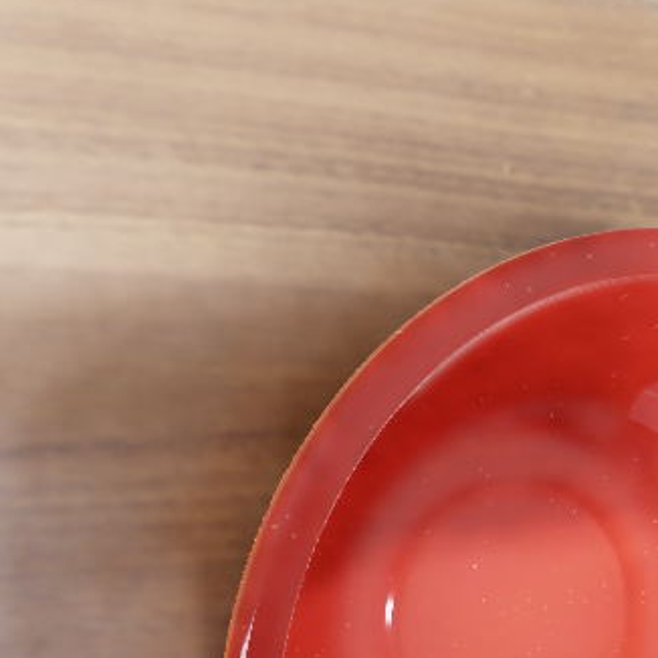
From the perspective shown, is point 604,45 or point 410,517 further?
point 604,45

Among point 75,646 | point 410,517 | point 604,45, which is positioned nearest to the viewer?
point 75,646

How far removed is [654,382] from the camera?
0.603 ft

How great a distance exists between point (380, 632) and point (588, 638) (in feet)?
0.178

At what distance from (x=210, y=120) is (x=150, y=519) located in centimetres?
8.8

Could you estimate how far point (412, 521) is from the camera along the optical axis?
177 millimetres

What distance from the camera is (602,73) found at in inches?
8.16

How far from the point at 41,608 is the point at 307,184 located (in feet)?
0.353

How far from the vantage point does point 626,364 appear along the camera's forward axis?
181 millimetres

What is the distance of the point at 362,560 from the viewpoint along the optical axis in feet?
0.563

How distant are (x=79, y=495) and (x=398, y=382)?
2.99 inches

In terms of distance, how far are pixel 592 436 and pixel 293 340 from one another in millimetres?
77

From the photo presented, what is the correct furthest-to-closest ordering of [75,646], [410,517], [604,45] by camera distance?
[604,45] → [410,517] → [75,646]

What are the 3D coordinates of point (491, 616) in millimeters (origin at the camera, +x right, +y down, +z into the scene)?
(38, 67, 181)

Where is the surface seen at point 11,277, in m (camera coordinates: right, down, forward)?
(-0.065, -0.011, 0.154)

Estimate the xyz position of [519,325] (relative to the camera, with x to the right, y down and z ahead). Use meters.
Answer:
(0.037, 0.000, 0.158)

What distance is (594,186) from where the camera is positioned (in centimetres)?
20.4

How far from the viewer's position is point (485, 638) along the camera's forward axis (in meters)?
0.180

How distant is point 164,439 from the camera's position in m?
0.162

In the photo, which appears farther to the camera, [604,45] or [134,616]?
[604,45]

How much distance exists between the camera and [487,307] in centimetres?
12.6

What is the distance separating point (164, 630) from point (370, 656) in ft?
0.152

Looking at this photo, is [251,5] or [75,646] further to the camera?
[251,5]
